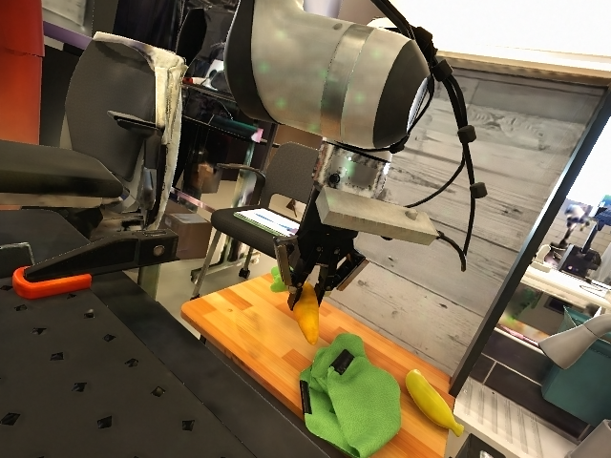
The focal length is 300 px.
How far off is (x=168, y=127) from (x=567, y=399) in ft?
3.973

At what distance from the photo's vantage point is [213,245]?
1.304 meters

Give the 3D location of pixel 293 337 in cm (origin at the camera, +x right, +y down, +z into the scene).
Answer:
(-1.9, 17.0, 47.5)

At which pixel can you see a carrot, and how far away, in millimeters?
(308, 326), 377 millimeters

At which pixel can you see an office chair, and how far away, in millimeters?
[99,166], 1136 millimeters

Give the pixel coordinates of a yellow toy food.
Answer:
(429,396)

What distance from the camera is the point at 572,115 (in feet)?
1.288

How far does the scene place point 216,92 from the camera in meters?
1.493

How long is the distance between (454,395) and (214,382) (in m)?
0.414

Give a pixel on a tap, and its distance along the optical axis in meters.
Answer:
[553, 346], 0.376 meters

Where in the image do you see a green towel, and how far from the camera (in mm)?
(331, 390), 370 mm

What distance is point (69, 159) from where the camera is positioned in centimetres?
110.2

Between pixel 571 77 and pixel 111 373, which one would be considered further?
pixel 571 77

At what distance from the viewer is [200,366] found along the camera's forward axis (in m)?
0.197

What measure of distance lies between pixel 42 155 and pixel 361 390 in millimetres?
1290

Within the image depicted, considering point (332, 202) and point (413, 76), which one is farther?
point (332, 202)

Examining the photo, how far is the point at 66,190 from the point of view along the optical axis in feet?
3.064

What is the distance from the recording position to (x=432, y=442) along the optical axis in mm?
366

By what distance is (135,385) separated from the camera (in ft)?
0.519

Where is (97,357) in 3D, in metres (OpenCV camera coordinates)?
(-0.114, 0.071, 0.167)

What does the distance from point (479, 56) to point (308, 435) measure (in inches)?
21.38

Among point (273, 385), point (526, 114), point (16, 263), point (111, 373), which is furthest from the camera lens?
point (526, 114)
